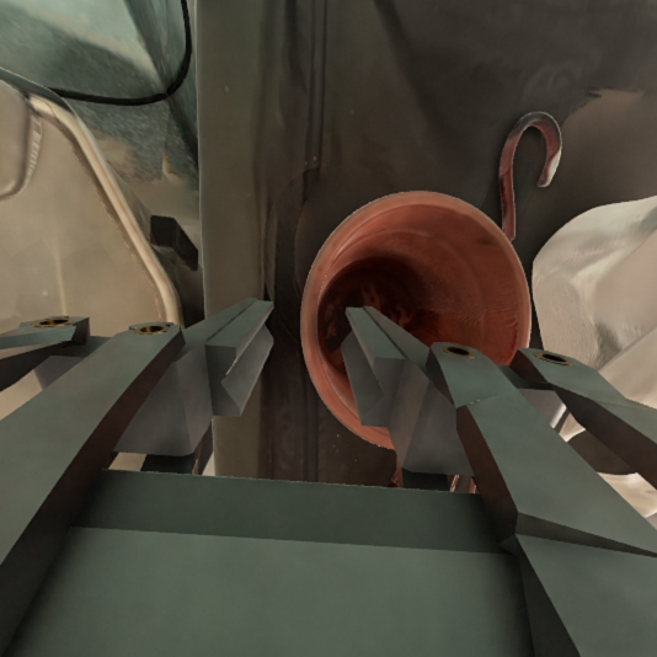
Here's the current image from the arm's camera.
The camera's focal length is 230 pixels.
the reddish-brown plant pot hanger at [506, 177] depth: 0.208 meters
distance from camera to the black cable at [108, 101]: 0.236 meters
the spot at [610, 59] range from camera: 0.221 meters
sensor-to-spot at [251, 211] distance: 0.152 meters
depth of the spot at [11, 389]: 0.158 meters
